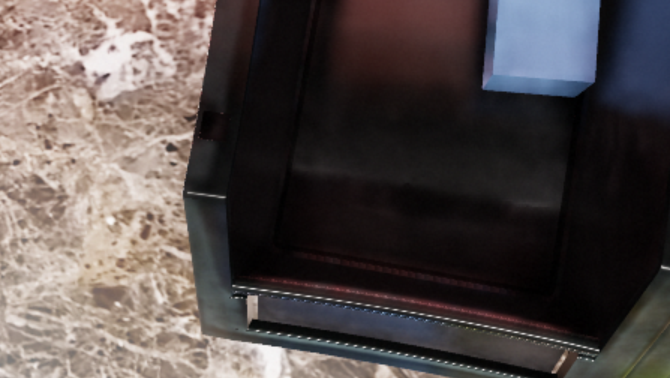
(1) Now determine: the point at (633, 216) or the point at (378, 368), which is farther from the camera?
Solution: point at (378, 368)
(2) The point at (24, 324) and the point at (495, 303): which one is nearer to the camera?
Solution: point at (495, 303)
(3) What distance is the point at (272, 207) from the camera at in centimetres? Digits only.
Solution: 20.7
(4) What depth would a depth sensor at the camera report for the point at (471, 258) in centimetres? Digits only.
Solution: 21.6
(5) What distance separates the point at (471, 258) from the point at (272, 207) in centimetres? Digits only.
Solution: 7.0
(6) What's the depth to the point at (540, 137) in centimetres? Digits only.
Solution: 21.8
